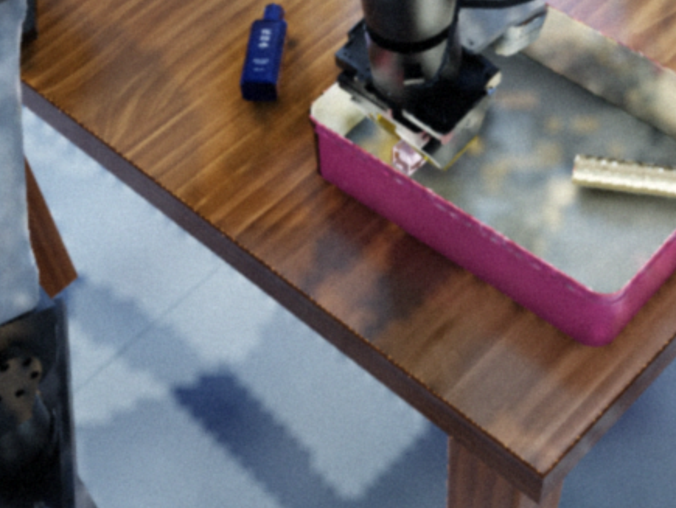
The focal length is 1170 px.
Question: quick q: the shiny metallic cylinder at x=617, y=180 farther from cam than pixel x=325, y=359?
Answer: no

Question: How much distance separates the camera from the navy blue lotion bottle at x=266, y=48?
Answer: 887 mm

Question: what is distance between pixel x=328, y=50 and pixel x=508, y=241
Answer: 266 mm

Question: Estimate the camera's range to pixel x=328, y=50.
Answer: 912 mm

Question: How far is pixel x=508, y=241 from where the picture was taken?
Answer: 722 mm

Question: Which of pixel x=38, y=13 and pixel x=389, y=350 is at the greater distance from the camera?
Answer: pixel x=38, y=13

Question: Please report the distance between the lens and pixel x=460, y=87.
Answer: 738 mm

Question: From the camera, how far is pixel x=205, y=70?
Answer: 909 mm

